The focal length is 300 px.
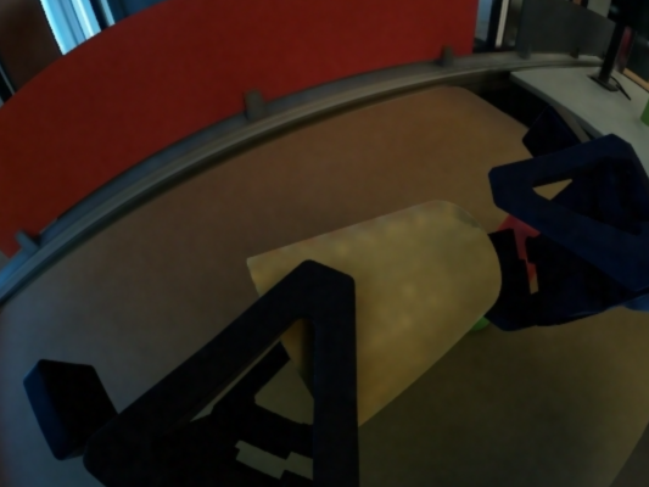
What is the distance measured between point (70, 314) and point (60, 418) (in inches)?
21.53

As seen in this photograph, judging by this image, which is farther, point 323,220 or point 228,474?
point 323,220

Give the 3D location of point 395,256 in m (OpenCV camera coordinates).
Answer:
(0.021, 0.004, 0.088)

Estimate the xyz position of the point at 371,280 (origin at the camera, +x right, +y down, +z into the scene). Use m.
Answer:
(0.013, 0.011, 0.083)

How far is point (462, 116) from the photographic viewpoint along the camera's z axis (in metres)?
0.66

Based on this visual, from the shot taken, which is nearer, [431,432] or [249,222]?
[431,432]

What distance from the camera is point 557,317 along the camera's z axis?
0.396ft

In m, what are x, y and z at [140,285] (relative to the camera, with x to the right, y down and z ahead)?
(-0.325, 0.070, 0.450)

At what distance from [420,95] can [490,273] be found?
79.4 centimetres

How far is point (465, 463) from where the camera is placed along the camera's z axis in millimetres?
249

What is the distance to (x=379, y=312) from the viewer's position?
7.9 cm

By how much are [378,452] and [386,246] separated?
303 mm

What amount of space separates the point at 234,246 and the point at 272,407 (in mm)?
262

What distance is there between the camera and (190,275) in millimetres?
450

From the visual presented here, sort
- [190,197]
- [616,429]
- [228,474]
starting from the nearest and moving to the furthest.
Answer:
[228,474]
[616,429]
[190,197]

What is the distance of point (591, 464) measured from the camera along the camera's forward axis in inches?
7.68

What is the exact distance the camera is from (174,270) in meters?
0.46

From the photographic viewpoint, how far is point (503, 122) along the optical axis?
2.085 ft

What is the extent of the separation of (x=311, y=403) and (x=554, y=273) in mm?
294

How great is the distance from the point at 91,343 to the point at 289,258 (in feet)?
1.73

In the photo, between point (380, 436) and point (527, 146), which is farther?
point (380, 436)

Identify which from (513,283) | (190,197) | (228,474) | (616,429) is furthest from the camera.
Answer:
(190,197)

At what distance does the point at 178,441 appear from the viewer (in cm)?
5.5
